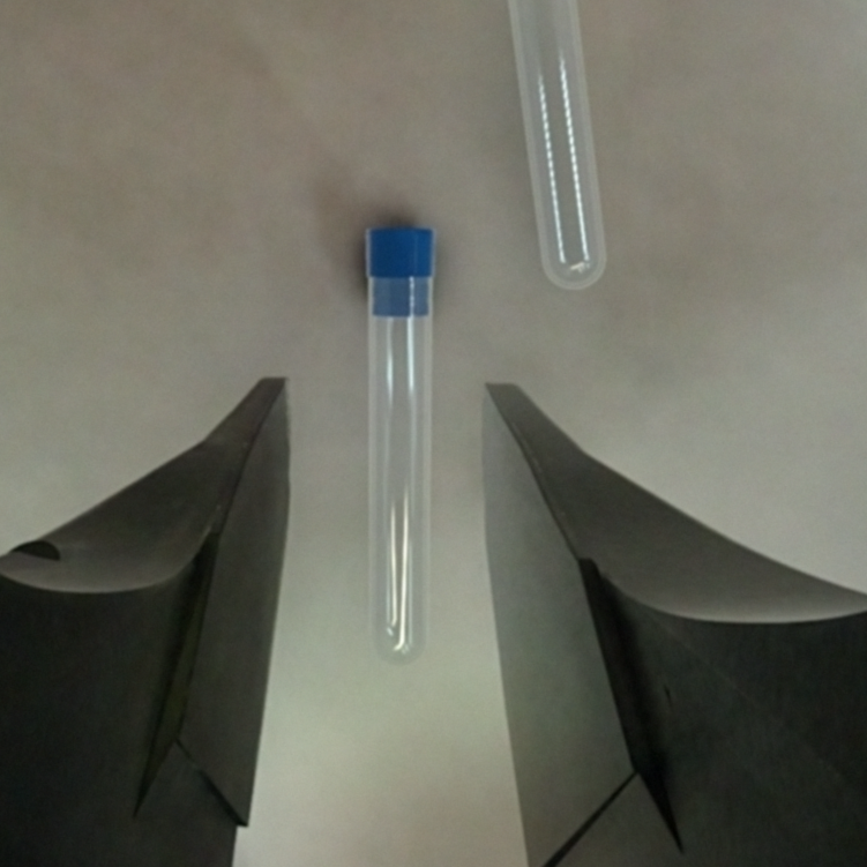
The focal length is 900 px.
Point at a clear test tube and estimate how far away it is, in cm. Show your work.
Pixel: (397, 389)
Endpoints: (400, 278), (400, 665)
Size in pixels = 665 − 278 = 387 px
Actual size ≈ 7.4 cm
Depth = focal length × actual size / size in pixels = 900 × 7.4 / 387 = 17.2 cm
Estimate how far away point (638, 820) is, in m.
0.069
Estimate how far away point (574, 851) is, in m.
0.093
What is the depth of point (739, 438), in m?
0.177
